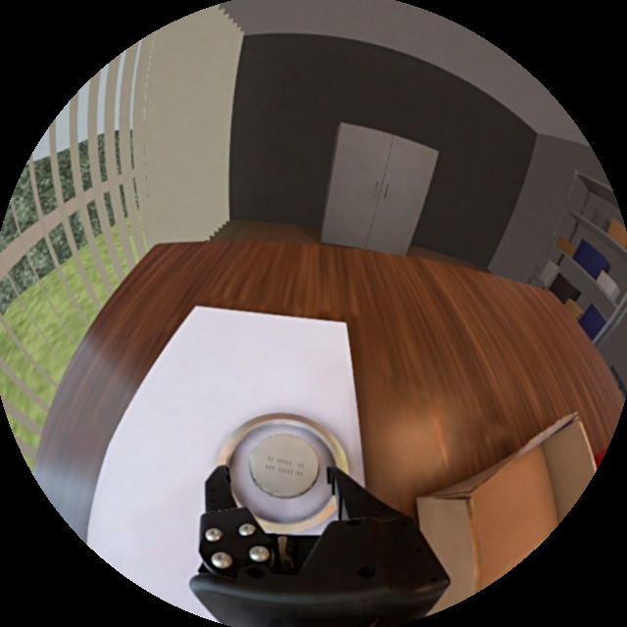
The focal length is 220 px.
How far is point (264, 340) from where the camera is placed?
0.223 meters

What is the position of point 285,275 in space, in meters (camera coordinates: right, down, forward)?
(-0.040, -0.055, 0.318)

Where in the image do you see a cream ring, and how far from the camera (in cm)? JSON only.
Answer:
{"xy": [312, 424], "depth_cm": 15.4}

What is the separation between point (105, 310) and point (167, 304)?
10.6cm

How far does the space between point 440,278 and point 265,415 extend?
1.321ft

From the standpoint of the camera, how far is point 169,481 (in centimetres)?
10.7

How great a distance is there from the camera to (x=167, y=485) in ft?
0.340

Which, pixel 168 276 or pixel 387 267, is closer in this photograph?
pixel 168 276

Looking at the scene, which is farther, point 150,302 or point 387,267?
point 387,267

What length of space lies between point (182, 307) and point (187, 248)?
0.170m

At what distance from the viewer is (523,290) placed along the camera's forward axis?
18.67 inches

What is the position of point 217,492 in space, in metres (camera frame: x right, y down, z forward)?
(-0.043, 0.080, 0.071)

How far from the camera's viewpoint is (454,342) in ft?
0.856

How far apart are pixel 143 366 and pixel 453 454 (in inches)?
12.21

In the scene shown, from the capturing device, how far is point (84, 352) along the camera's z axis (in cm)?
16.2

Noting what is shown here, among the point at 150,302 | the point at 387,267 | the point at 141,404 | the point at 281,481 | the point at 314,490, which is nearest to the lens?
the point at 281,481

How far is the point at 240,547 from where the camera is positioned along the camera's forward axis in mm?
32

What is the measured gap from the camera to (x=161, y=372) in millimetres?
173
